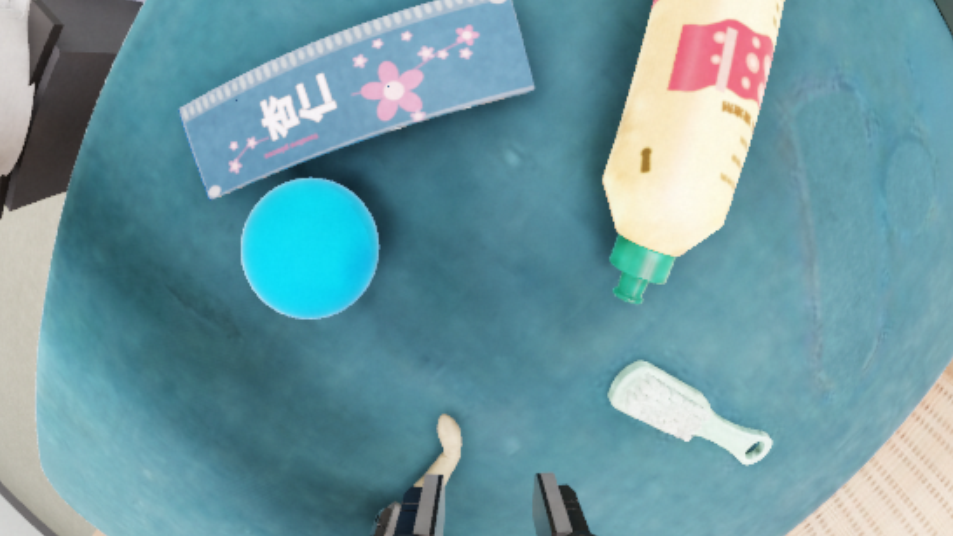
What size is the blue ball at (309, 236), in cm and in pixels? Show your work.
Real span ≈ 5.9 cm
Edges: (309, 178), (309, 319)
Apparent span = 319 - 178 = 141 px
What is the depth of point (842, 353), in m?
0.251
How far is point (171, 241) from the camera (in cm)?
21.7
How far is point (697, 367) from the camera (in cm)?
25.0
